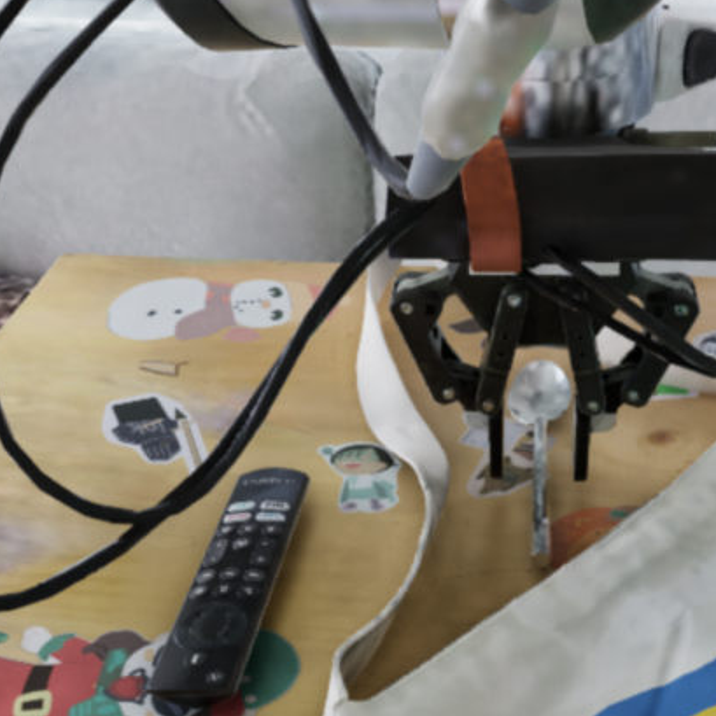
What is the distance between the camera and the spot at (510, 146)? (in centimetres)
51.1

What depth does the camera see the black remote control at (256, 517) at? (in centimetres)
61.2

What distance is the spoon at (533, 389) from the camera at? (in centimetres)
71.8

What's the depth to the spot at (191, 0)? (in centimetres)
43.1

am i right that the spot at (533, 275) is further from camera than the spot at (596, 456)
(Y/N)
N.

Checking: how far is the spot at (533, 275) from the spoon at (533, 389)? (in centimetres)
24.0

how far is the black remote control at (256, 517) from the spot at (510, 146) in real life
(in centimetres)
21.3

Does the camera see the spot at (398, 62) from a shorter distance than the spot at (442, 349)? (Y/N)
N.

